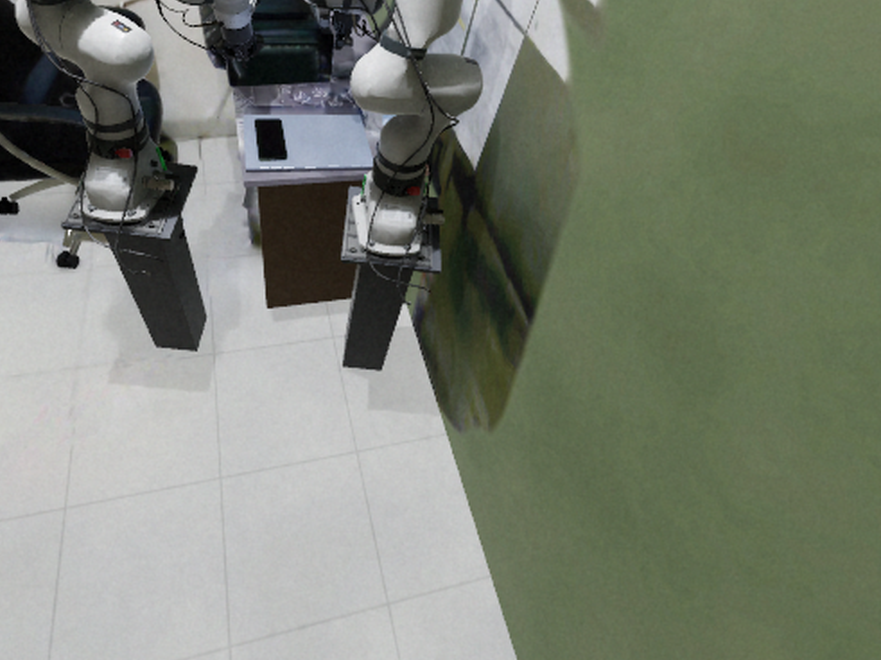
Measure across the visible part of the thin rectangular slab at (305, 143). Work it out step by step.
Real span ≈ 32.6 cm
Endpoints: (244, 143), (367, 143)
Span in pixels = 367 − 244 = 123 px
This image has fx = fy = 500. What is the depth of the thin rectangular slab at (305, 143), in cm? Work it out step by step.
Distance from the camera = focal length × real span ÷ span in pixels = 500 × 32.6 ÷ 123 = 132.5 cm
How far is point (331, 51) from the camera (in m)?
1.447
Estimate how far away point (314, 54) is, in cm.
144.1
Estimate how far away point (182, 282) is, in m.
1.403
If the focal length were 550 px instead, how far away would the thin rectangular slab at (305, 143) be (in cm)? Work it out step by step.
Distance from the camera = focal length × real span ÷ span in pixels = 550 × 32.6 ÷ 123 = 145.8 cm
